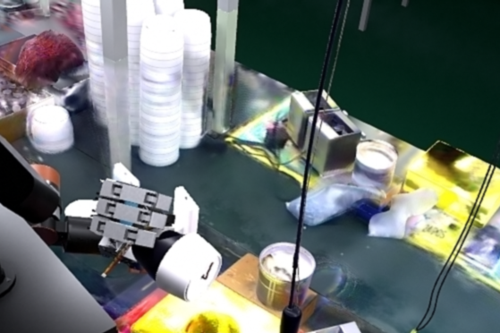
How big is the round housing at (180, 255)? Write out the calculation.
Physical span ~ 10.5 cm
Opposite edges: (155, 281), (200, 236)
Span in the image = sqrt((200 - 155)**2 + (281 - 236)**2) = 64 px
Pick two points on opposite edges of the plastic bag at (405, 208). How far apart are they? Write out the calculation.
Physical span ~ 19.9 cm
Opposite edges: (378, 236), (427, 187)
Span in the image = sqrt((427 - 378)**2 + (236 - 187)**2) = 69 px
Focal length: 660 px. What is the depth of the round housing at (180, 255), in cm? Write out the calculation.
Depth = focal length * physical span / span in the image = 660 * 10.5 / 64 = 108.3 cm
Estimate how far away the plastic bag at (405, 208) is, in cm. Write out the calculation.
Depth = focal length * physical span / span in the image = 660 * 19.9 / 69 = 190.3 cm
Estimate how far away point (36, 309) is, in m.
0.778
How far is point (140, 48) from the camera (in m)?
1.762
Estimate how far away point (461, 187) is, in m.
1.972
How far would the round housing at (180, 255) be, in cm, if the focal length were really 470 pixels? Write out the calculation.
Depth = focal length * physical span / span in the image = 470 * 10.5 / 64 = 77.1 cm
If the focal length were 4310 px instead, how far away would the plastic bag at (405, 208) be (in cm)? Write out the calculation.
Depth = focal length * physical span / span in the image = 4310 * 19.9 / 69 = 1243.0 cm
